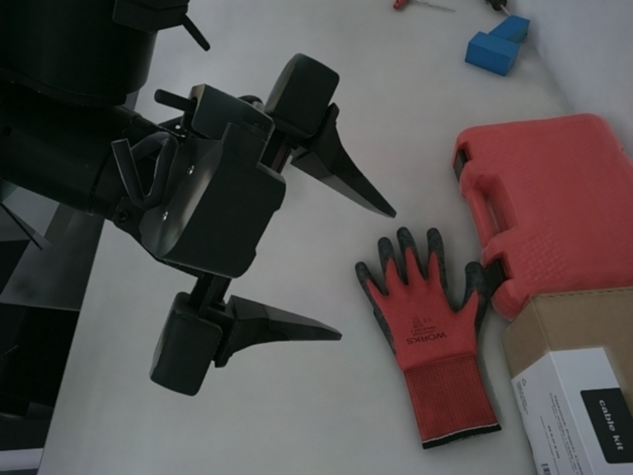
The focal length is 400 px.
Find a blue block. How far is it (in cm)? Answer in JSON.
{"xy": [494, 56], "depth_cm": 71.0}
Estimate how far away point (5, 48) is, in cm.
14.9
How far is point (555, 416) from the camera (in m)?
0.364
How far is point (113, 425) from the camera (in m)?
0.479
